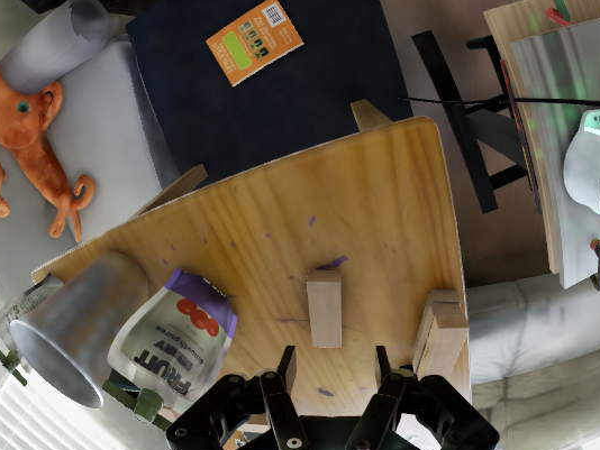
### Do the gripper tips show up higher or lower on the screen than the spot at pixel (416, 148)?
Lower

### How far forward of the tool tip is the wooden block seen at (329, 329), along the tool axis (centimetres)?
5 centimetres

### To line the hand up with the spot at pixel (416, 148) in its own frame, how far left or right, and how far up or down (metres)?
Right 0.05 metres, up 0.14 metres

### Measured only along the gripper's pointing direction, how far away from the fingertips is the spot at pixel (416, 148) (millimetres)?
13 millimetres

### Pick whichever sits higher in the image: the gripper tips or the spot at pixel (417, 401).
The gripper tips

